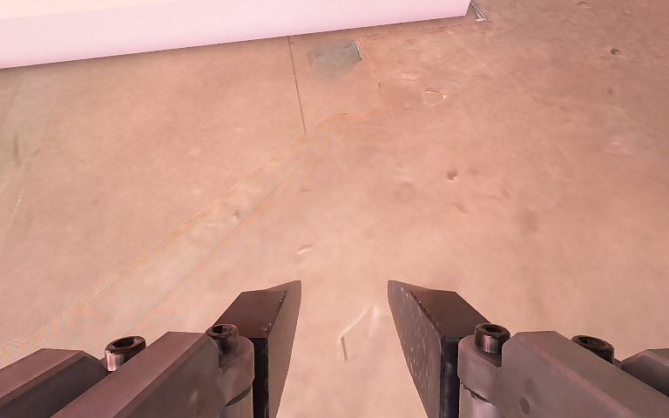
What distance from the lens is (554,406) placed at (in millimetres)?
36

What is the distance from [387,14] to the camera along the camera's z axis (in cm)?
30.4

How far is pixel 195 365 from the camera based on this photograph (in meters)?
0.04

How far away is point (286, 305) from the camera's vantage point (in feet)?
0.27

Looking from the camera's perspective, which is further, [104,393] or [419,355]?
[419,355]

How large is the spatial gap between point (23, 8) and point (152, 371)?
1.169 ft

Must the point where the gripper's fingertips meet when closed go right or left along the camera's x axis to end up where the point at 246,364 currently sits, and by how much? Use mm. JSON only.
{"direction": "left", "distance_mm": 17}

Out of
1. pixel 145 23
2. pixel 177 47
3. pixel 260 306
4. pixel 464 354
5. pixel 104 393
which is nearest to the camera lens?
pixel 104 393

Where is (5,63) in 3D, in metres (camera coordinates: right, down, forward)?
(-0.272, -0.121, 0.274)

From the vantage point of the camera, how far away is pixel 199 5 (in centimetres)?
26.7

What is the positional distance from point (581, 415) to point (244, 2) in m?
0.32

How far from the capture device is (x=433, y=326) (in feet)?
0.21

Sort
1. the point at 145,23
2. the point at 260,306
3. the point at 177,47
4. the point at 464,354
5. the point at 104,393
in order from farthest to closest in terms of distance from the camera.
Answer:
the point at 177,47 > the point at 145,23 > the point at 260,306 > the point at 464,354 > the point at 104,393

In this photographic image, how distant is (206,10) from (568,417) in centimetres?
32.6

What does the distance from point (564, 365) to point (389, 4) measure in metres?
0.33

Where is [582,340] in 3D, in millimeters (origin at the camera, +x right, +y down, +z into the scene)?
(37, 20, 50)

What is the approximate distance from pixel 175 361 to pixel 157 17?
31.5 cm

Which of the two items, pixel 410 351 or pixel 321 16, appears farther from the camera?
pixel 321 16

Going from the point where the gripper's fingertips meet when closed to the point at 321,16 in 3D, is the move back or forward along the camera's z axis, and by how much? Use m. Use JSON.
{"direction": "forward", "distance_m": 0.173}

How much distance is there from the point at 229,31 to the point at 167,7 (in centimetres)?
4.9

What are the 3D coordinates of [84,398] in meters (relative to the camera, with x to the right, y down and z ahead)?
(-0.022, 0.017, 0.030)

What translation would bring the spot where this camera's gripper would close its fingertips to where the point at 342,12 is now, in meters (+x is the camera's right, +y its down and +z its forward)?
(0.004, -0.203, 0.174)

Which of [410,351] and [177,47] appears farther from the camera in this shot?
[177,47]

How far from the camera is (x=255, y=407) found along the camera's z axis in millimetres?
60

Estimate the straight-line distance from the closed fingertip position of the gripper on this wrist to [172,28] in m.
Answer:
0.28

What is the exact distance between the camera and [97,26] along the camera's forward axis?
26.5 centimetres

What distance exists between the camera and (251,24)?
11.31 inches
